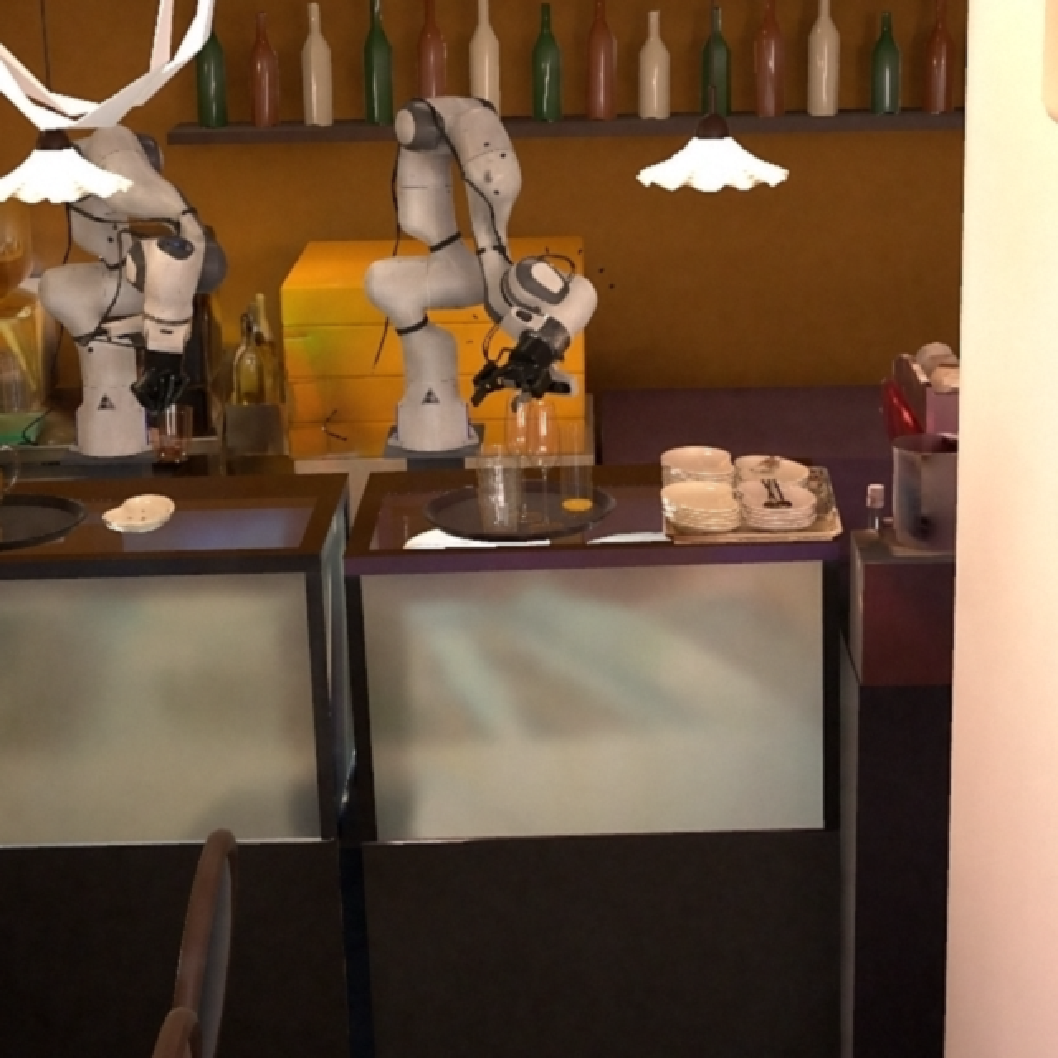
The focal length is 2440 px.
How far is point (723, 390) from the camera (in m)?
6.198
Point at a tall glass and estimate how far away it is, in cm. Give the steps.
Location: (571, 437)
Endpoints: (575, 423), (577, 518)
Span in pixels = √((577 - 575)² + (518 - 423)²) = 95 px
Actual span ≈ 17.5 cm
Depth = focal length × actual span / span in pixels = 2440 × 17.5 / 95 = 449.5 cm
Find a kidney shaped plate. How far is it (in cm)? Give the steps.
Location: (151, 503)
Endpoints: (102, 517), (173, 505)
Span in pixels = √((173 - 102)² + (517 - 505)²) = 72 px
Actual span ≈ 14.0 cm
Depth = focal length × actual span / span in pixels = 2440 × 14.0 / 72 = 474.4 cm
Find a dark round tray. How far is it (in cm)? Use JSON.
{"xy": [52, 524], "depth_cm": 453.3}
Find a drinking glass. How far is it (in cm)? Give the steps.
Location: (174, 430)
Endpoints: (150, 433), (191, 433)
Span in pixels = 191 - 150 = 41 px
Actual span ≈ 7.3 cm
Depth = focal length × actual span / span in pixels = 2440 × 7.3 / 41 = 434.4 cm
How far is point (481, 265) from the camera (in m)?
4.734
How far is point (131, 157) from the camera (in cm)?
451.4
